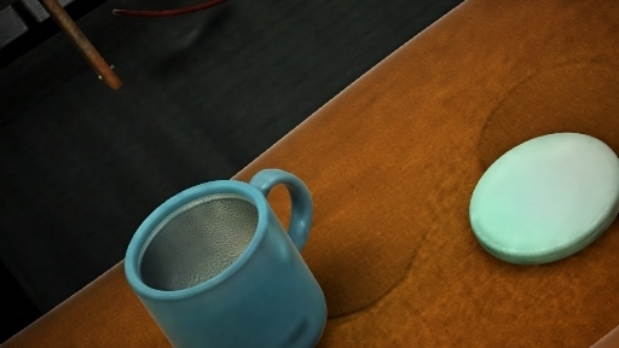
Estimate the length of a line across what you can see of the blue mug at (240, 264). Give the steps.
True size: about 9.2 cm
Endpoints: (127, 279), (302, 256)
Size in pixels = sqrt((302 - 127)^2 + (279 - 256)^2) = 177 px
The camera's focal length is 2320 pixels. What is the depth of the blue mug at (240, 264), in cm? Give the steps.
Depth = focal length * true size / size in pixels = 2320 * 9.2 / 177 = 120.6 cm
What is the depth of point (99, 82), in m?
2.318
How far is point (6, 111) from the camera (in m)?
2.352
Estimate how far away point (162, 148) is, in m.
2.197
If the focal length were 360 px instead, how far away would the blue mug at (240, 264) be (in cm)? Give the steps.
Depth = focal length * true size / size in pixels = 360 * 9.2 / 177 = 18.7 cm
